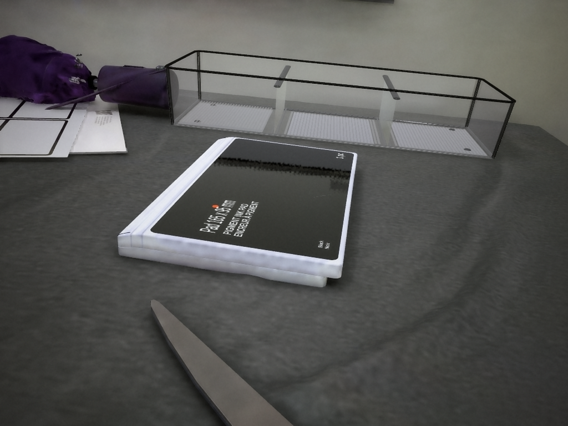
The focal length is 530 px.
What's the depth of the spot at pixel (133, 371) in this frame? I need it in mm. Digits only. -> 205
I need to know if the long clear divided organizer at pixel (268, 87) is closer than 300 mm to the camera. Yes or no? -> No
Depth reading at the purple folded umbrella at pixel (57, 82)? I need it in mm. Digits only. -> 531
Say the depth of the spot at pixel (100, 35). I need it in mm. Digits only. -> 663
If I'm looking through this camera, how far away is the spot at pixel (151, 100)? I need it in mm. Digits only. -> 530
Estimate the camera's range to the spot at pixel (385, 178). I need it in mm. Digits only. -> 433
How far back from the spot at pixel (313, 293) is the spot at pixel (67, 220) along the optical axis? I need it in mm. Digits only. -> 52
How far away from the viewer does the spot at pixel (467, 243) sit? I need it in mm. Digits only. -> 334
